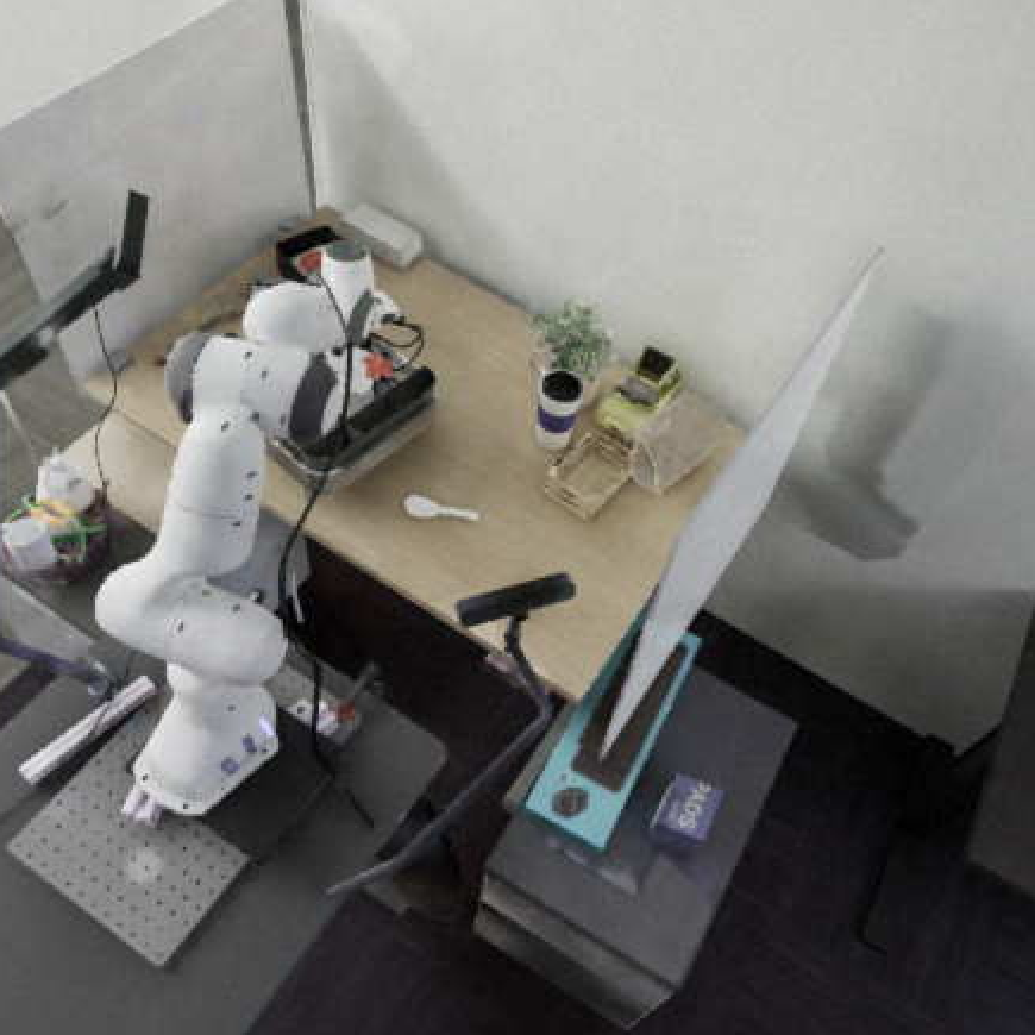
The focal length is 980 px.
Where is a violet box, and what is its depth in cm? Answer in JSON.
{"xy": [691, 798], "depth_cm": 173.8}
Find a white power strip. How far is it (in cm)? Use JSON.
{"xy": [393, 243], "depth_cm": 223.2}
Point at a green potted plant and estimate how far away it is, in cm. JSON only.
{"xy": [569, 360], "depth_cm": 195.8}
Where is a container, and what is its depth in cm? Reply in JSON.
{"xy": [36, 503], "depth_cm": 186.1}
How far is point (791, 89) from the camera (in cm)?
159.5
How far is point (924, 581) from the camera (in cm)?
220.4
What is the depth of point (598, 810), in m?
1.76
